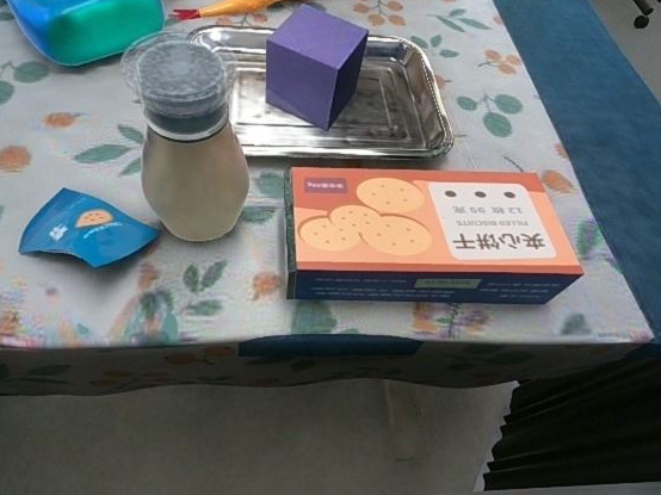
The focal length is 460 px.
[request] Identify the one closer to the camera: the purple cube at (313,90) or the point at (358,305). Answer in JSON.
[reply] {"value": "point at (358,305)"}
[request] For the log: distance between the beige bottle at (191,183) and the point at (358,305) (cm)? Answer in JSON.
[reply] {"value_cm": 14.7}
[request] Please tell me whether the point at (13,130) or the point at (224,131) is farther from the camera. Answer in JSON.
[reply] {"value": "point at (13,130)"}
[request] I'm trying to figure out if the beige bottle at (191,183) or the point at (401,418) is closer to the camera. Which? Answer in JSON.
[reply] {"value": "beige bottle at (191,183)"}
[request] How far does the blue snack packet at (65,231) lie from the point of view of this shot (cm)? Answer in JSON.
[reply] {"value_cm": 31.3}
